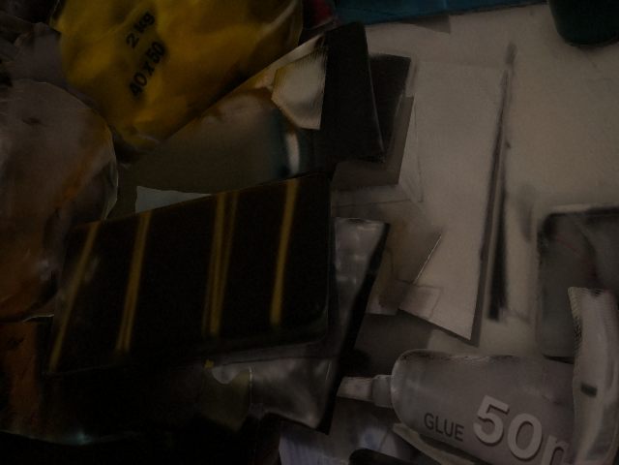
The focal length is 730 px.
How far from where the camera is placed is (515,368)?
29.9 centimetres

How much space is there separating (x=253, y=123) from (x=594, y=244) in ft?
0.578

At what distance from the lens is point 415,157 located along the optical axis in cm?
39.6

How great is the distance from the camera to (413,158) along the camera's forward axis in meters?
0.396

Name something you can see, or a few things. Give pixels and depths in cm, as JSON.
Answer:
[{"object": "black gold-striped rectangle", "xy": [144, 312], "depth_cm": 32.8}, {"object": "white card", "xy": [445, 177], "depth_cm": 37.9}]

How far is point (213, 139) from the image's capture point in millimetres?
393

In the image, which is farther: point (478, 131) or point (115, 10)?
point (115, 10)

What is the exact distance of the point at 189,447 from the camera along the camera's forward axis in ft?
0.981

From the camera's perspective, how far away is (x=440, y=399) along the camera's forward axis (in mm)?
294

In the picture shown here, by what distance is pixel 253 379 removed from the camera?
1.004 ft

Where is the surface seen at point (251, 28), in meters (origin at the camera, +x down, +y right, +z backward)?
(-0.122, -0.034, -0.438)

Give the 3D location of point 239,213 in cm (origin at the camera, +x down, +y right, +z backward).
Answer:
(-0.9, -3.2, -33.2)

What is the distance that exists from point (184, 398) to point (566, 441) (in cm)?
15.4

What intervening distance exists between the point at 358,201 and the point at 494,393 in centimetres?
12.9

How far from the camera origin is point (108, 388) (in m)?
0.317

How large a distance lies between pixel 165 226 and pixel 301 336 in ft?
0.336

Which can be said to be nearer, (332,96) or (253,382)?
(253,382)

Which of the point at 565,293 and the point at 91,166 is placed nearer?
the point at 565,293
